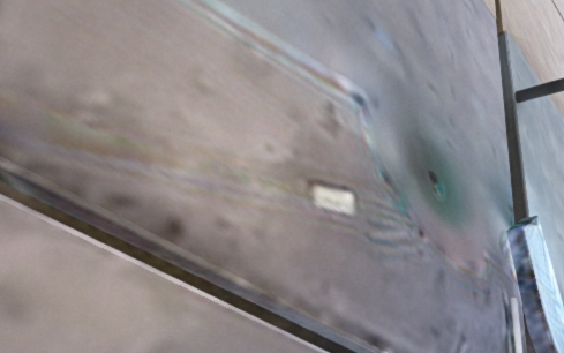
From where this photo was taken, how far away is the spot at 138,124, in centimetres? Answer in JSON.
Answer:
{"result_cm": 17.5}
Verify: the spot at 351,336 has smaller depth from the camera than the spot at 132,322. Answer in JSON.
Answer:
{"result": false}
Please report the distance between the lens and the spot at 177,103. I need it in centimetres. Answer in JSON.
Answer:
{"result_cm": 19.4}
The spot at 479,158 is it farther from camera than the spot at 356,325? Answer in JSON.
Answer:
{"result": true}
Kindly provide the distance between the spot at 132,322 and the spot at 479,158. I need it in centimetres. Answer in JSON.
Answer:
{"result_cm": 40.6}
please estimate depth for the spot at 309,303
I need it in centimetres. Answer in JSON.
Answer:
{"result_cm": 20.4}
